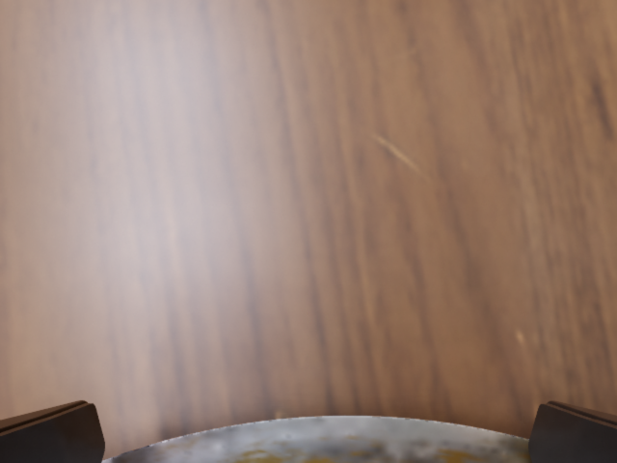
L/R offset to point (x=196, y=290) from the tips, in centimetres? left 2.6 cm
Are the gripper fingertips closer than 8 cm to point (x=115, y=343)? yes
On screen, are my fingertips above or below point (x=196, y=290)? below
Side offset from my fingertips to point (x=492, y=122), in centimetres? right 4.0 cm
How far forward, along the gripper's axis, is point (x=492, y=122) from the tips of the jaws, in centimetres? approximately 6.3 cm
